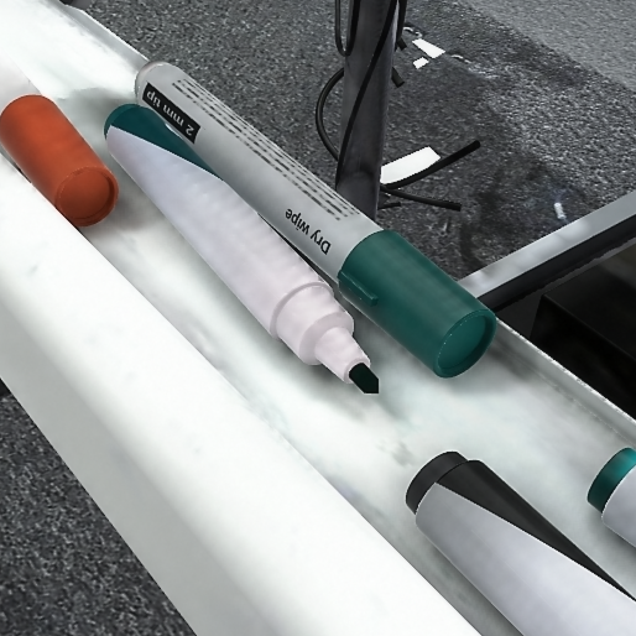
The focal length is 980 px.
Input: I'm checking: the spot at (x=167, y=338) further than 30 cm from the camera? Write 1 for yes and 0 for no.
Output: 0
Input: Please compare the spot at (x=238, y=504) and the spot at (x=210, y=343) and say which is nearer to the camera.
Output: The spot at (x=238, y=504).
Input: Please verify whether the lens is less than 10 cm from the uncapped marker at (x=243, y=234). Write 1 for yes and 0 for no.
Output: 0
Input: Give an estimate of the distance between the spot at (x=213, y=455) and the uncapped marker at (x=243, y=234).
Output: 7.6 cm.
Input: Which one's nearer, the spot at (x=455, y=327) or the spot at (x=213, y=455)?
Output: The spot at (x=213, y=455).
